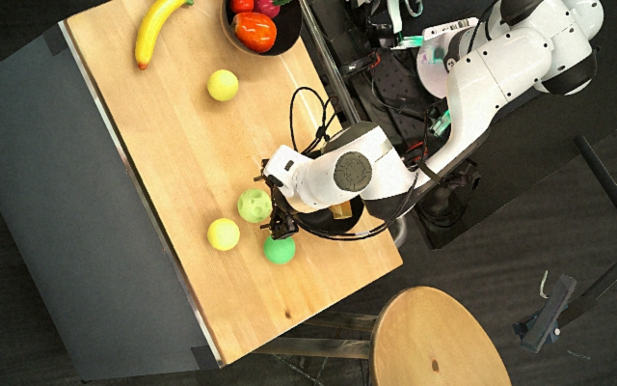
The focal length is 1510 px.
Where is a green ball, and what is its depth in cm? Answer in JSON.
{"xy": [283, 249], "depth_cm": 285.1}
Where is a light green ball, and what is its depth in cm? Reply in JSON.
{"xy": [249, 206], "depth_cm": 283.1}
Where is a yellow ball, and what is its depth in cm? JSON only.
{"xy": [219, 234], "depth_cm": 279.5}
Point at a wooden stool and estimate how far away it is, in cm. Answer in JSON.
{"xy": [401, 345], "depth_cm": 314.8}
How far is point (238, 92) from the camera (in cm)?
291.8
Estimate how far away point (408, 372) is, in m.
3.155
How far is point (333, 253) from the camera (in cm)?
297.3
